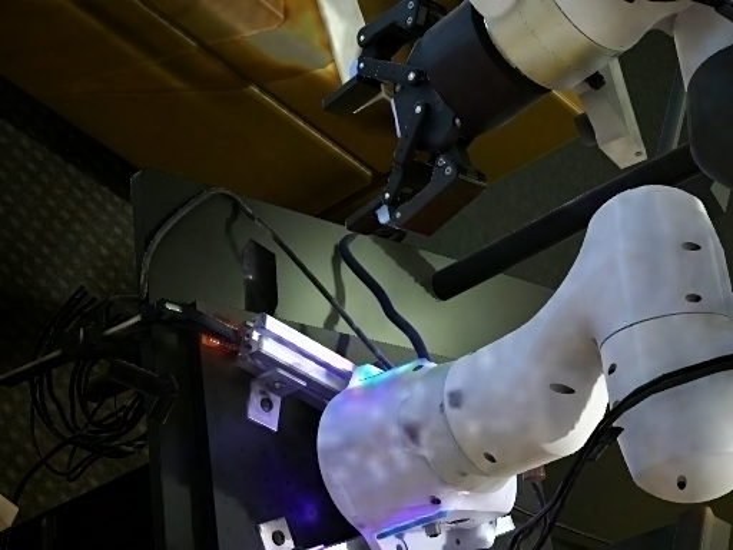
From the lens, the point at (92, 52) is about 2.29 m away.
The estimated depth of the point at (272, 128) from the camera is 2.37 m.
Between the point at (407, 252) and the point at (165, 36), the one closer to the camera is the point at (407, 252).
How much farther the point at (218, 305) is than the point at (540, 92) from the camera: 0.54 m.
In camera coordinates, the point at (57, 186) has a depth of 2.50 m.
